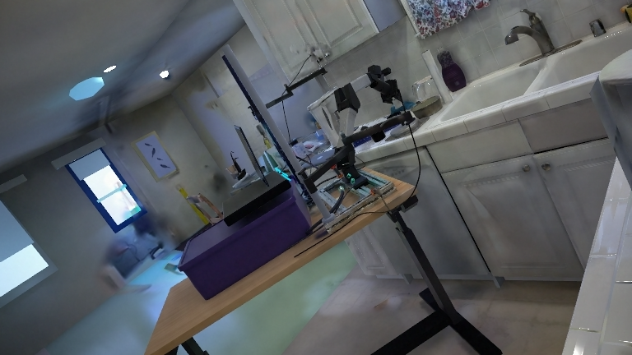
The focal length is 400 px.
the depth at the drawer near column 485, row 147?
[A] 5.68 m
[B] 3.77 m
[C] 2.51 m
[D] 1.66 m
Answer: [D]
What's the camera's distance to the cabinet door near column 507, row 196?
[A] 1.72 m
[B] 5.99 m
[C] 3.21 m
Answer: [A]
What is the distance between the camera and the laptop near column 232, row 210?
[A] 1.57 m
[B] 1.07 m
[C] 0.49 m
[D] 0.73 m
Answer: [A]
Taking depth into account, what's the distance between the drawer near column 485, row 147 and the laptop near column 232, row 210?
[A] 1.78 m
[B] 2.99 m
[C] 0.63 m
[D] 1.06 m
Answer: [D]
